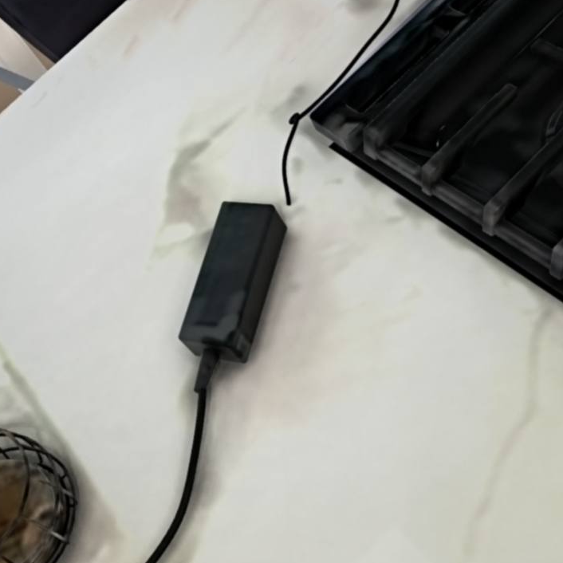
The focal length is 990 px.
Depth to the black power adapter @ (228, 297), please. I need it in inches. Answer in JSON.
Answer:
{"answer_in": 28.4}
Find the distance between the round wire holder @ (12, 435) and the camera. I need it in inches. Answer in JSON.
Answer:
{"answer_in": 27.2}
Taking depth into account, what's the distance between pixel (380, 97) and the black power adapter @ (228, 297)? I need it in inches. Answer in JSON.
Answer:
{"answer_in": 7.9}
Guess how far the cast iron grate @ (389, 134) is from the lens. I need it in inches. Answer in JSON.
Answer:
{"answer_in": 29.9}
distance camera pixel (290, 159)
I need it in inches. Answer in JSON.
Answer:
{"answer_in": 32.1}
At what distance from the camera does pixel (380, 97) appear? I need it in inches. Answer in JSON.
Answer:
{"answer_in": 30.6}
